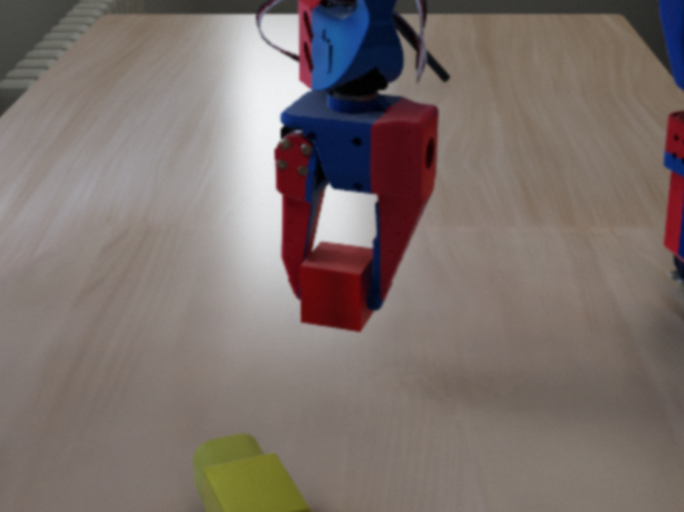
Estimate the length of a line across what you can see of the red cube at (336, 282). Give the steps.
Actual span ~ 4.2 cm
Endpoints: (336, 243), (336, 328)
Span in the image = 328 - 243 = 85 px
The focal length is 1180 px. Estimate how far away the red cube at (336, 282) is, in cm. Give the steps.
Distance = focal length * actual span / span in the image = 1180 * 4.2 / 85 = 58.3 cm
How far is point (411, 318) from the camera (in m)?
0.645
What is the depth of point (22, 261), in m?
0.720
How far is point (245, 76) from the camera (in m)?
1.095
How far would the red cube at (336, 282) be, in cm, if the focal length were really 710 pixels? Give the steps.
Distance = focal length * actual span / span in the image = 710 * 4.2 / 85 = 35.1 cm
